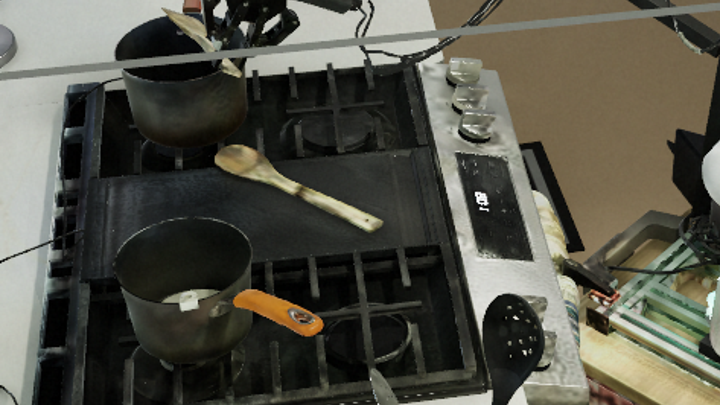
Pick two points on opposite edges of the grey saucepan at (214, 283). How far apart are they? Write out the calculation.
Physical size ≈ 18.0 cm
Edge pixels: (198, 218), (231, 351)
Size in pixels = sqrt((231 - 198)^2 + (351 - 218)^2) = 137 px
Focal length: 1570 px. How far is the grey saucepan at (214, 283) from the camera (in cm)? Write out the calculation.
Distance from the camera = focal length * physical size / size in pixels = 1570 * 18.0 / 137 = 206.3 cm
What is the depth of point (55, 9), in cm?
271.6
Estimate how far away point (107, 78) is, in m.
2.540
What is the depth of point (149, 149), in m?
2.394
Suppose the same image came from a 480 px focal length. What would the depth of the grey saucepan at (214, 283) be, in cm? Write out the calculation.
Distance from the camera = focal length * physical size / size in pixels = 480 * 18.0 / 137 = 63.1 cm
